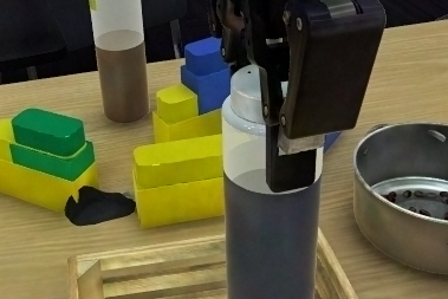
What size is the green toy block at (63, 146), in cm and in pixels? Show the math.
True span ~ 6.8 cm
Edges: (13, 131), (94, 156)
Apparent span = sqrt((94 - 13)**2 + (156 - 131)**2) = 85 px
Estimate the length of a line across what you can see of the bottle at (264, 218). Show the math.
True span ~ 4.7 cm
Edges: (224, 220), (318, 217)
Apparent span = sqrt((318 - 224)**2 + (220 - 217)**2) = 94 px
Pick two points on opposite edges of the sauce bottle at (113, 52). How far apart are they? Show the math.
True span ~ 4.8 cm
Edges: (95, 54), (145, 50)
Apparent span = sqrt((145 - 95)**2 + (54 - 50)**2) = 50 px
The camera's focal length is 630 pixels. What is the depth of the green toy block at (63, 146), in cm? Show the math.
Distance = focal length * true span / apparent span = 630 * 6.8 / 85 = 50.4 cm
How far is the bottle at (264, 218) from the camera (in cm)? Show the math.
Distance = focal length * true span / apparent span = 630 * 4.7 / 94 = 31.5 cm
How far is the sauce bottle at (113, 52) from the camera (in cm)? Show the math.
Distance = focal length * true span / apparent span = 630 * 4.8 / 50 = 60.5 cm
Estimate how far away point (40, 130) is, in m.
0.493
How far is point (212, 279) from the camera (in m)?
0.408
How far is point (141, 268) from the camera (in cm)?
46.2
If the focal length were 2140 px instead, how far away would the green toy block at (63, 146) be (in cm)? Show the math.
Distance = focal length * true span / apparent span = 2140 * 6.8 / 85 = 171.2 cm
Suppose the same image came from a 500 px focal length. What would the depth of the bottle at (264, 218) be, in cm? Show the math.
Distance = focal length * true span / apparent span = 500 * 4.7 / 94 = 25.0 cm
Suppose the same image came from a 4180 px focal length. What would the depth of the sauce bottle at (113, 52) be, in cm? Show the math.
Distance = focal length * true span / apparent span = 4180 * 4.8 / 50 = 401.3 cm
